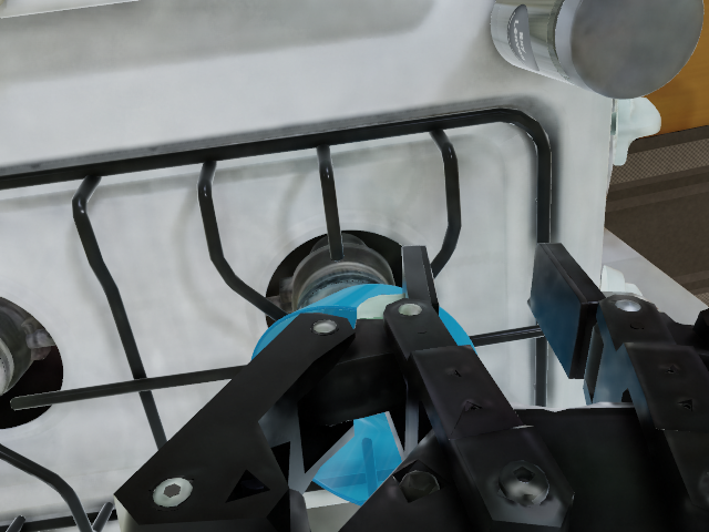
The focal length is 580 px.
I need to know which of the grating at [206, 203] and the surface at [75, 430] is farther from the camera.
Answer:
The surface at [75, 430].
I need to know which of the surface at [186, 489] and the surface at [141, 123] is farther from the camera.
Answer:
The surface at [141, 123].
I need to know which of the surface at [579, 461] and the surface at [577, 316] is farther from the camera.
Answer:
The surface at [577, 316].
